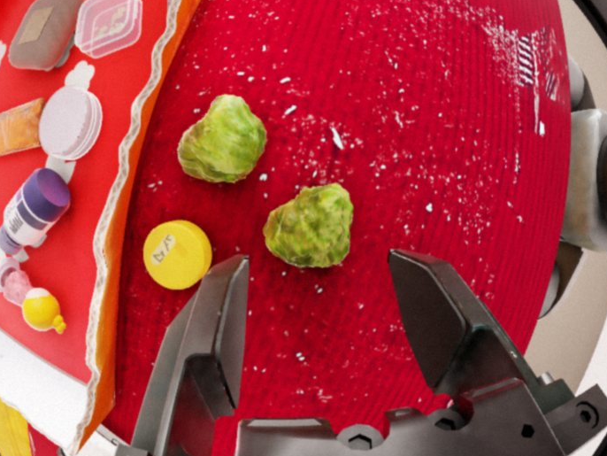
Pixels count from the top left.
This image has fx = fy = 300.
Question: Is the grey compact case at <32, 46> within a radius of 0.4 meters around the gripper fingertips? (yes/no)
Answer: Yes.

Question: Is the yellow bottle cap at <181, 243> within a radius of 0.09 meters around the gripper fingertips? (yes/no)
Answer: Yes.

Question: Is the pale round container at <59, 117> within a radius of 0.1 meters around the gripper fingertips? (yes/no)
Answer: No.

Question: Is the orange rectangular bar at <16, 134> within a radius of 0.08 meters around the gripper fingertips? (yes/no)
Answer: No.

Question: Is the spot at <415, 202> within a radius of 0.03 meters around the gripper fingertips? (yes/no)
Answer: No.

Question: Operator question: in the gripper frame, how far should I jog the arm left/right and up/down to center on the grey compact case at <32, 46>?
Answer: Left by 0.160 meters, up by 0.104 meters.

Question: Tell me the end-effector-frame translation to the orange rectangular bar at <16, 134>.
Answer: Left by 0.178 meters, up by 0.055 meters, forward by 0.042 meters.

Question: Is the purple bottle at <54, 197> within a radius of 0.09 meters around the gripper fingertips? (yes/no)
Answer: No.

